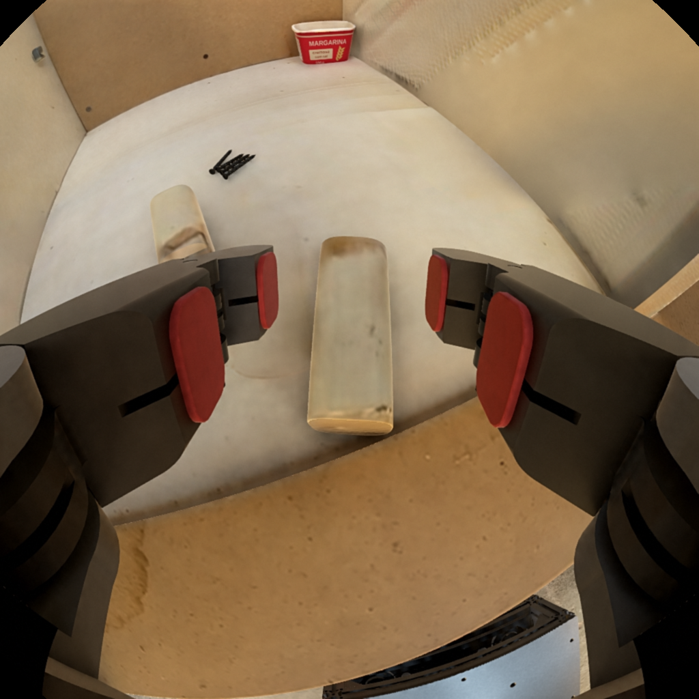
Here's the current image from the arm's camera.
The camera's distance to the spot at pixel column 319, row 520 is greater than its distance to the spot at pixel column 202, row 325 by 8.4 centimeters.
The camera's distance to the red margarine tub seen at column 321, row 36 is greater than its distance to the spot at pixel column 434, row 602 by 26.8 centimeters.
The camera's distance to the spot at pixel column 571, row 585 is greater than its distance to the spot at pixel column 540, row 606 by 25.0 centimeters.
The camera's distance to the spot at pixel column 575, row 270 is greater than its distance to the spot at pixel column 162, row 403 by 19.6 centimeters.
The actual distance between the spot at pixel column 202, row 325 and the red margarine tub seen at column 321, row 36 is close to 69.2 centimeters.
